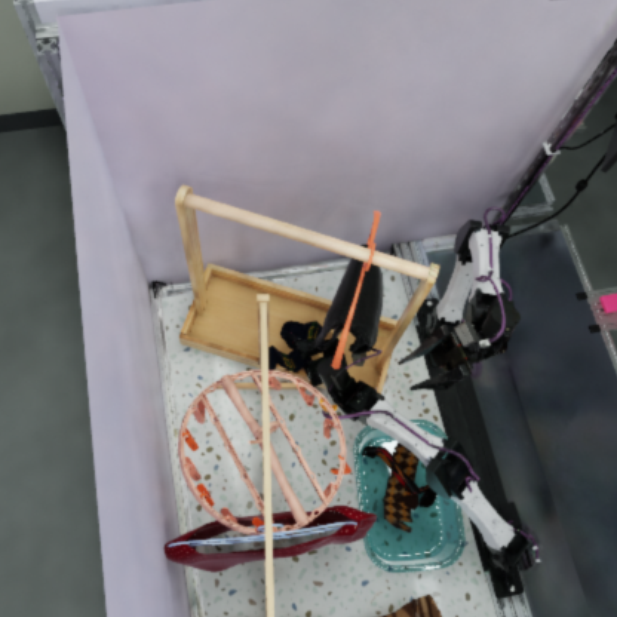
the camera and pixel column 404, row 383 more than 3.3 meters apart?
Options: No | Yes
No
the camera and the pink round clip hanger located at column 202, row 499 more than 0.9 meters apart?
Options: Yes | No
Yes
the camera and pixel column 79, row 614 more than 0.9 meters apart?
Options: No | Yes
Yes
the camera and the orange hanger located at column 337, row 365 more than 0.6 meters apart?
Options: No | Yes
Yes
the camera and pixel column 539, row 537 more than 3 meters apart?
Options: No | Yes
No
